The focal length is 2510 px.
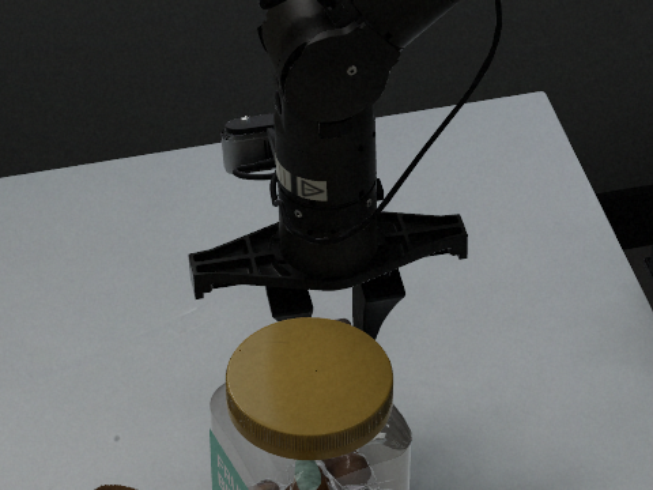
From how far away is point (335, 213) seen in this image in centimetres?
142.1

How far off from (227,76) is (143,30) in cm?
11.0

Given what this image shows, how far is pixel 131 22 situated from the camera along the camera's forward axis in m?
2.42

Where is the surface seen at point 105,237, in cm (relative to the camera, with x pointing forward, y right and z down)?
(168.9, -14.9, -0.5)

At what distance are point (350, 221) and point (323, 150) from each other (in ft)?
0.18

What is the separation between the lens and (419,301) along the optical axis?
164.3cm

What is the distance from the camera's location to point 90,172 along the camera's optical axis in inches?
68.41

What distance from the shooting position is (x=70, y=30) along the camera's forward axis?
241.2 centimetres

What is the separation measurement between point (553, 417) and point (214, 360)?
8.63 inches

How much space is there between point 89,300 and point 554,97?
107.0 cm

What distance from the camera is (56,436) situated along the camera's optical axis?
1555 mm

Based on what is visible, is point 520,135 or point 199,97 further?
point 199,97

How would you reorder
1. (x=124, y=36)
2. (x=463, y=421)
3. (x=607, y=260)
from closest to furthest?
(x=463, y=421), (x=607, y=260), (x=124, y=36)

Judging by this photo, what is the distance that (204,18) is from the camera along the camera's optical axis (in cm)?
244.1

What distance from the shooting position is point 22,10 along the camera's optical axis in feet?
7.82

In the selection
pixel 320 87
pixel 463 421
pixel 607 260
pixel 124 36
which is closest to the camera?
pixel 320 87

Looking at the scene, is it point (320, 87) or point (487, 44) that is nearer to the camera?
point (320, 87)

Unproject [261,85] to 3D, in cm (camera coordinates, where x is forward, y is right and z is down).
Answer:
(251.4, -6.5, -16.0)

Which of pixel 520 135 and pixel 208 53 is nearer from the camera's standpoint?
pixel 520 135

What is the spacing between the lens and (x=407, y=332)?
1.62 metres

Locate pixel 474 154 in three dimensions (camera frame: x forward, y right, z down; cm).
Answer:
(175.2, 10.3, -6.3)

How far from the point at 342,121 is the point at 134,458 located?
0.29m

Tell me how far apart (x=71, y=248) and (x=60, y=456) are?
0.19 meters
